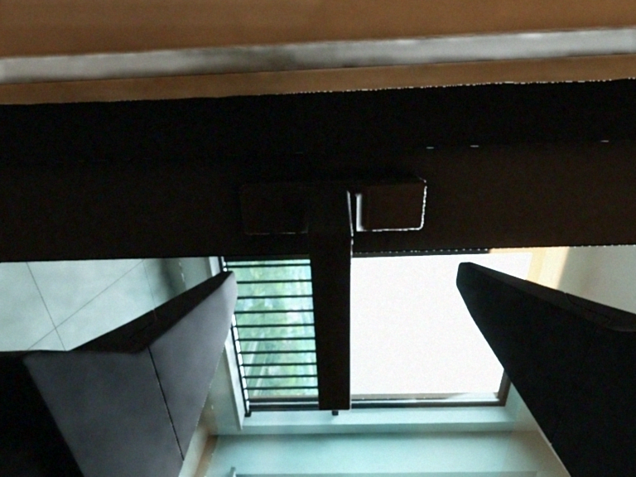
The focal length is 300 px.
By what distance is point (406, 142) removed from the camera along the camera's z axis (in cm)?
17.1

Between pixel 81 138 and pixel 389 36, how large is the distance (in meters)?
0.181

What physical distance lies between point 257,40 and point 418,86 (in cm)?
10.6

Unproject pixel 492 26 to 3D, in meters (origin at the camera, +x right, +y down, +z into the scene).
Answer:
(0.050, -0.060, 0.084)

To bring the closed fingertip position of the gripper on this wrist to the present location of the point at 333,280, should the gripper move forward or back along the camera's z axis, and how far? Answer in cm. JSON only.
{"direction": "forward", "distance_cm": 2.6}

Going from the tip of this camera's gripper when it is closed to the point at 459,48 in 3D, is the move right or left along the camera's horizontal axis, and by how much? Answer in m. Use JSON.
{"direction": "right", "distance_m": 0.040}

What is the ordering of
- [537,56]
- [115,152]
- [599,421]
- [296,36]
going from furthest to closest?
[115,152] → [537,56] → [296,36] → [599,421]

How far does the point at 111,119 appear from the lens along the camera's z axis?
16.9 cm

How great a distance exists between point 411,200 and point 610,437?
12.8 cm

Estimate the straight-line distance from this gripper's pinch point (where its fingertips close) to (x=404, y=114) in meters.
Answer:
0.106

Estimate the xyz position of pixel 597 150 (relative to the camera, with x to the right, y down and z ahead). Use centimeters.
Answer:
(16.9, -5.3, 17.9)

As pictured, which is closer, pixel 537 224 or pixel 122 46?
pixel 122 46

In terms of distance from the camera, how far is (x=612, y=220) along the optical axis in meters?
0.195

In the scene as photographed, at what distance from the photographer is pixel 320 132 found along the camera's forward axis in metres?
0.170

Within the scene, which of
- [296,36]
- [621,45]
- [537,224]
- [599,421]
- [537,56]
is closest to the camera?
[599,421]

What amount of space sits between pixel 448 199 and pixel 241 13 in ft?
0.512

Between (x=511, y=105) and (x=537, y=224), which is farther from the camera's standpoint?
(x=537, y=224)

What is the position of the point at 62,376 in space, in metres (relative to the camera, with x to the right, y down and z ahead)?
(-0.037, 0.020, 0.043)

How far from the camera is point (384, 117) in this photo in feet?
0.547

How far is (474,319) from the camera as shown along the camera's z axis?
103 millimetres

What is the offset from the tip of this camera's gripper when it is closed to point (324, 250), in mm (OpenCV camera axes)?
(-8, -10, 20)

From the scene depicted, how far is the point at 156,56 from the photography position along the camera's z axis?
0.096m

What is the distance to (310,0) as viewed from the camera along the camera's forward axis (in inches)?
3.25

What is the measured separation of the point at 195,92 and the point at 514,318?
7.03 inches

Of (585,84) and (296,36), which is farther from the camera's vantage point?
(585,84)

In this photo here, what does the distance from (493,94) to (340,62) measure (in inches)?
3.55

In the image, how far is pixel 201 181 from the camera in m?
0.189
